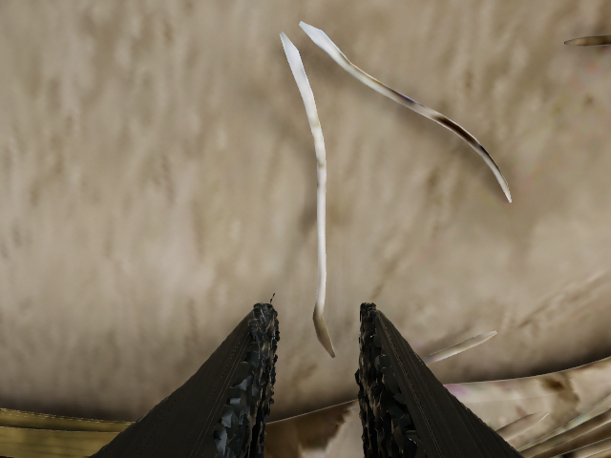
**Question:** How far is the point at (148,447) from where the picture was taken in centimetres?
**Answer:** 5.0 cm.

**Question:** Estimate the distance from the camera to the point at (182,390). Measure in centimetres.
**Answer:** 6.2 cm.

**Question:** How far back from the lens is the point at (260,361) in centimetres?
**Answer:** 7.9 cm.

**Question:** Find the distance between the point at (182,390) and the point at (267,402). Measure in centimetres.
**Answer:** 3.3 cm.

